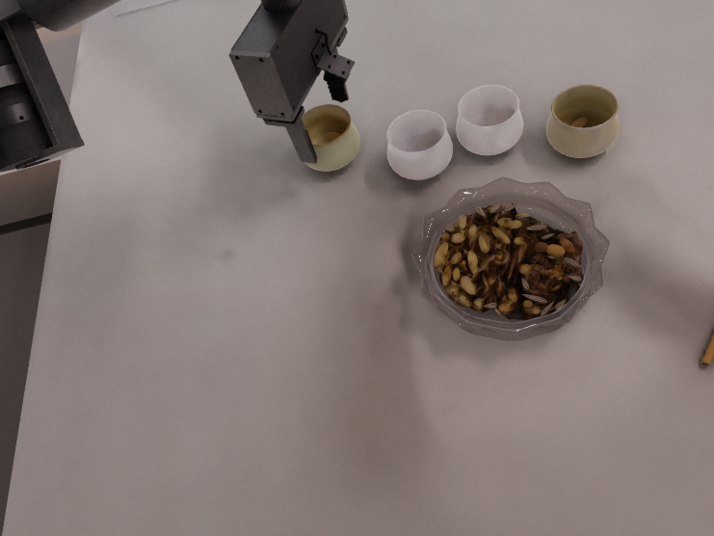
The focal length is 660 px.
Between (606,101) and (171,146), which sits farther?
(171,146)

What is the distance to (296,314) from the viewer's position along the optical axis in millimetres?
718

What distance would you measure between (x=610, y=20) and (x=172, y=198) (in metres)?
0.62

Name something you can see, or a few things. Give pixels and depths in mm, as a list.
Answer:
- white cup (489, 118): 808 mm
- clear bowl (530, 197): 702 mm

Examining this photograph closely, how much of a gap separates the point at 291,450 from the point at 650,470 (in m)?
0.32

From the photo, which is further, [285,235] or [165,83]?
[165,83]

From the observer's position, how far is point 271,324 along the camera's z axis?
0.72m

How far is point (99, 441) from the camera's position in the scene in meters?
0.68

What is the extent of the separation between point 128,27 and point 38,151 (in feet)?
1.75

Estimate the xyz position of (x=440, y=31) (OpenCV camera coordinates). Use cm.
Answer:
(11.7, -33.2, 93.2)

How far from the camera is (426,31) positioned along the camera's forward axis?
0.94m

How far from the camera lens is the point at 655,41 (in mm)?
836

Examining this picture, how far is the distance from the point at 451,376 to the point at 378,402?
75 millimetres

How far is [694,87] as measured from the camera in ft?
2.57

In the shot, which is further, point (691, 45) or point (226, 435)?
point (691, 45)

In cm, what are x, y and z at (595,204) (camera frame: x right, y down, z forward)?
(25.6, -6.8, 72.0)

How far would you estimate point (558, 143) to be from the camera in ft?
2.43

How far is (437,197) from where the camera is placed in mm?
769
